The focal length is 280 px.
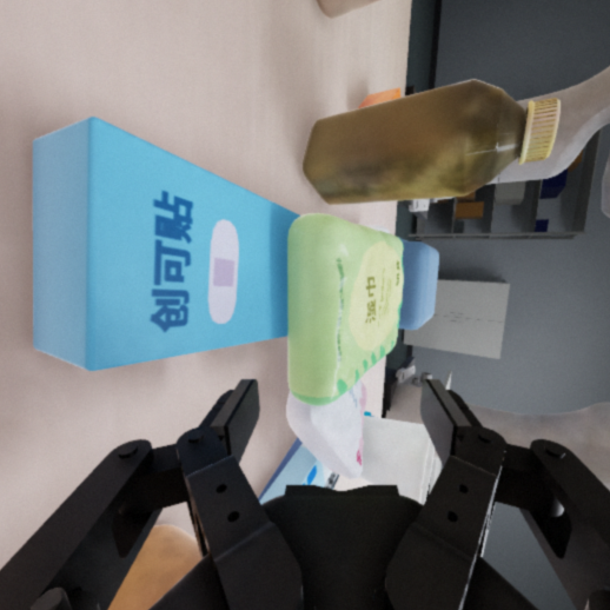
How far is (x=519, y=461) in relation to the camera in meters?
0.081

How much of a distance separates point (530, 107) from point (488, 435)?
18.7 cm

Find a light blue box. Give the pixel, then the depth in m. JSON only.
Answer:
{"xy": [130, 292], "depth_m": 0.098}

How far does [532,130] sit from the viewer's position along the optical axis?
152 millimetres

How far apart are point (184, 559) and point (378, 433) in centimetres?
17.5

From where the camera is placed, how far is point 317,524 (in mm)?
65

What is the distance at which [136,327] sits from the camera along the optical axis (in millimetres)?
100

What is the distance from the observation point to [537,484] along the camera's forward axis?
2.98 inches

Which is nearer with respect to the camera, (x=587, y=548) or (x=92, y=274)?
(x=587, y=548)

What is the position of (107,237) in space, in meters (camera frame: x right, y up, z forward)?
(-0.056, 0.019, 0.092)

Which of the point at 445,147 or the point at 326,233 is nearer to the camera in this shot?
the point at 326,233

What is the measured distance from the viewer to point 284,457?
25.0 centimetres

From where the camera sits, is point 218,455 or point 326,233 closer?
point 218,455

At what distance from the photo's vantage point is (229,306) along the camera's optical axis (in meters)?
0.131

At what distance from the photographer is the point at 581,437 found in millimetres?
343

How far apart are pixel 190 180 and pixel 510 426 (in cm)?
55.0

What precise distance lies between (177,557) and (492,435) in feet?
0.468

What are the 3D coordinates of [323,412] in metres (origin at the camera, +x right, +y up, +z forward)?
(0.015, -0.074, 0.189)
